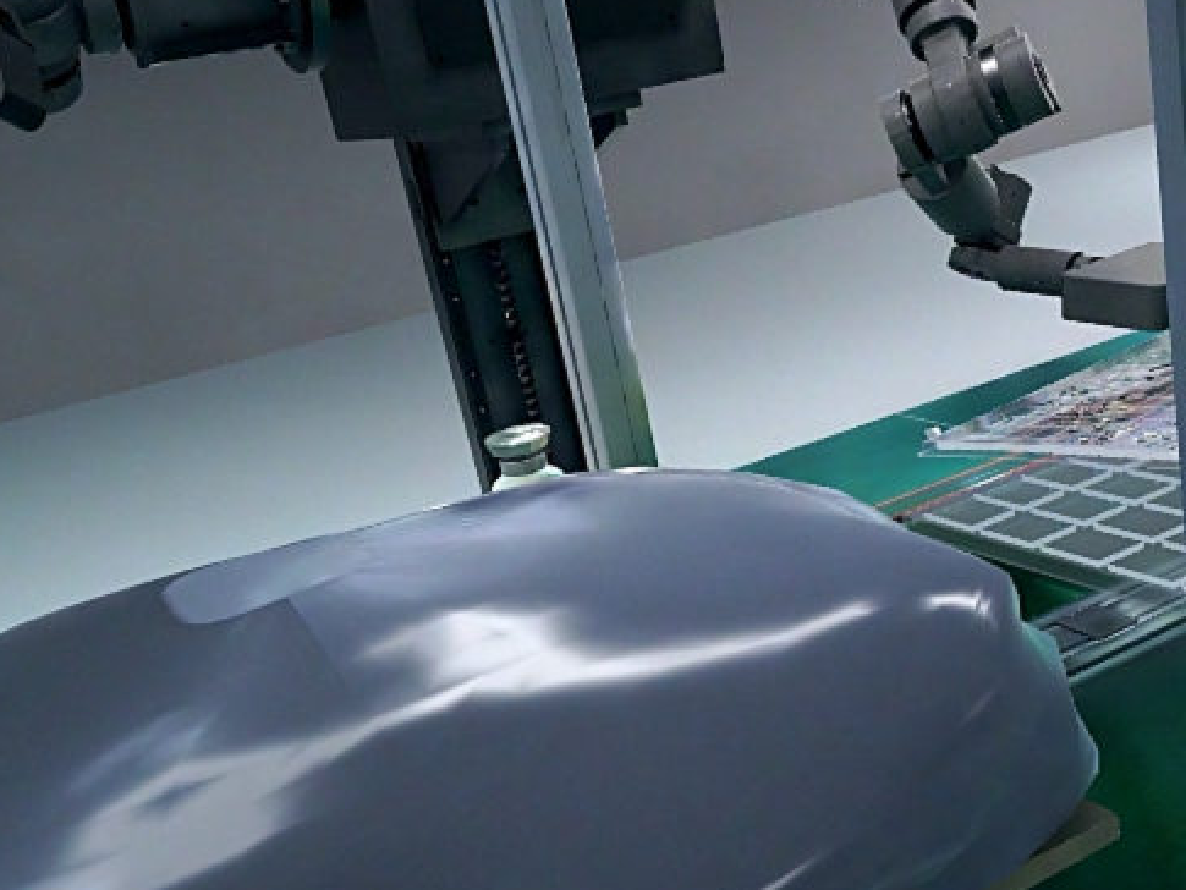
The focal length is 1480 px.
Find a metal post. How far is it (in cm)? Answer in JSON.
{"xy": [593, 343], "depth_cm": 103.1}
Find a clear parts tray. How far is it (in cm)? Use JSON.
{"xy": [962, 441], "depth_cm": 133.3}
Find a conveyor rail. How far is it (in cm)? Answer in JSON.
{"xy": [1150, 619], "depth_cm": 95.7}
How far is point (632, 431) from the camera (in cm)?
106.4
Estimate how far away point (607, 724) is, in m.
0.47
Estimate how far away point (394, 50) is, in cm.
120.1
